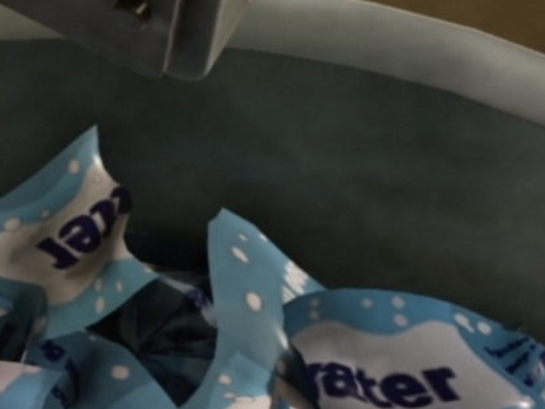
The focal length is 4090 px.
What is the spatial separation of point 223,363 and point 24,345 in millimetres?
43

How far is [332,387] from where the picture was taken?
828mm

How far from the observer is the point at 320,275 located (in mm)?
887

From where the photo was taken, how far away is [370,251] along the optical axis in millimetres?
878

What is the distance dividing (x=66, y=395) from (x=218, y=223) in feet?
0.19

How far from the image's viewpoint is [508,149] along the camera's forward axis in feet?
2.77

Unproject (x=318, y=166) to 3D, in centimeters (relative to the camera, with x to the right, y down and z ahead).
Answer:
(1.0, -0.8, 86.4)

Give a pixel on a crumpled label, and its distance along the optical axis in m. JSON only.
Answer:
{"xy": [406, 380], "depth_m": 0.830}

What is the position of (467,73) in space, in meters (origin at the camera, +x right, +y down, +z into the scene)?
(0.040, -0.027, 0.838)

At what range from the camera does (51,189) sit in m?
0.84

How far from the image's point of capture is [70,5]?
0.59 m

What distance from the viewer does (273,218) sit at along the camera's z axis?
2.877ft

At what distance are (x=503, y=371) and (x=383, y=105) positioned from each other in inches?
2.39

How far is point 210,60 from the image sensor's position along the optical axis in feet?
1.97
